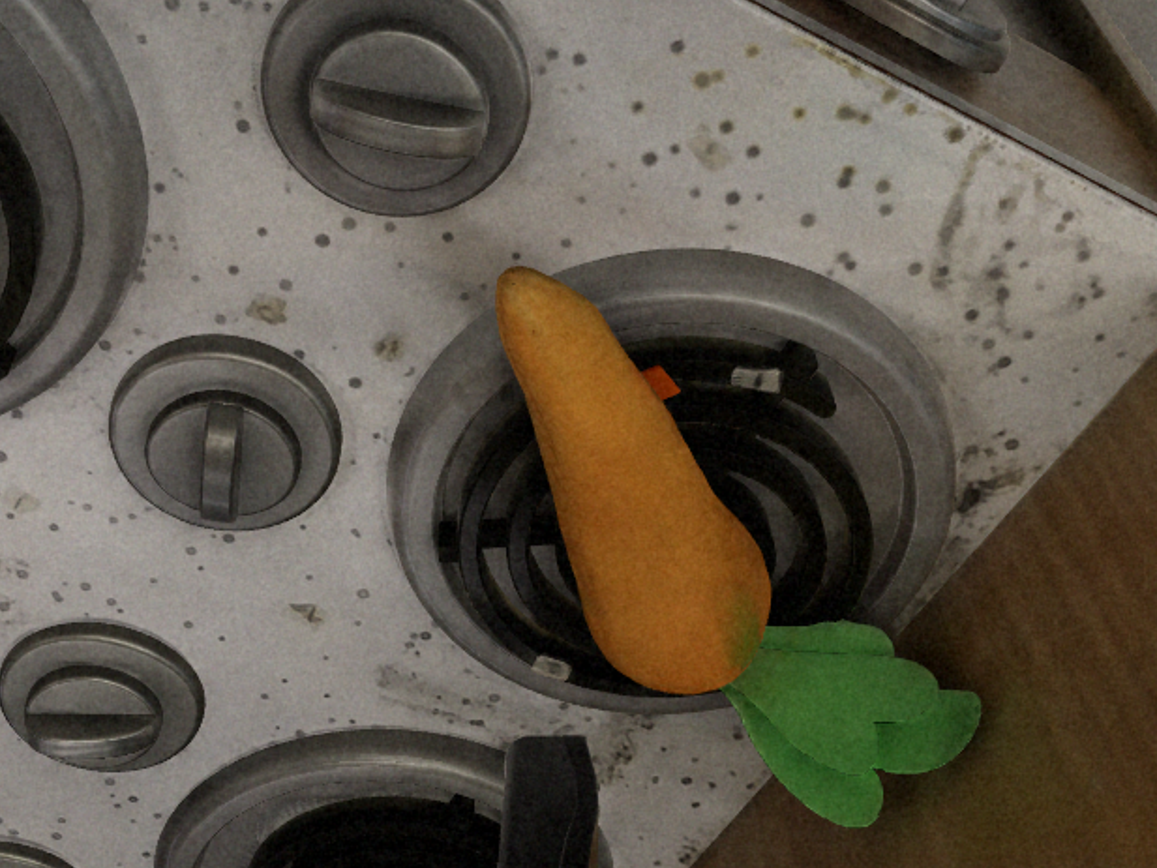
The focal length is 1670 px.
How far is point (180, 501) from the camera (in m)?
0.389
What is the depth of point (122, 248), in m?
0.344
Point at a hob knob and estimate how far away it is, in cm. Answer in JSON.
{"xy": [362, 100], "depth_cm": 31.8}
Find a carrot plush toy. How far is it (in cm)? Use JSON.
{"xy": [689, 610], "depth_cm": 35.1}
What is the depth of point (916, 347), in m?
0.375
